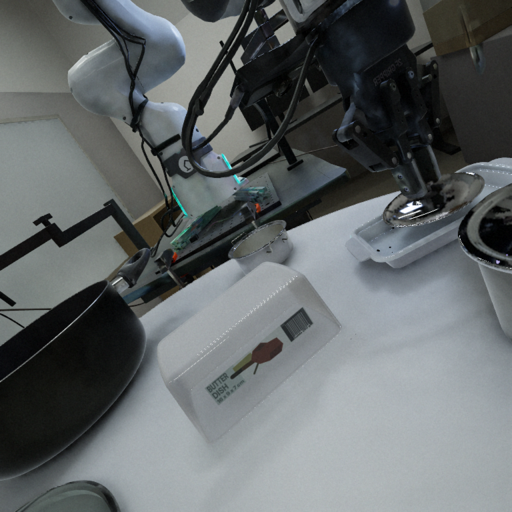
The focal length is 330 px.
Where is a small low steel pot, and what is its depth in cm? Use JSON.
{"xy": [260, 239], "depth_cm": 54.0}
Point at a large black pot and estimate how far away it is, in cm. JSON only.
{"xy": [41, 385], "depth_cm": 31.9}
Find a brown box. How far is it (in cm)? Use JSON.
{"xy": [439, 48], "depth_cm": 172.1}
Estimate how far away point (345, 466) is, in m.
0.18
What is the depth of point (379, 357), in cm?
23.3
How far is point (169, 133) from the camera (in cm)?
68.9
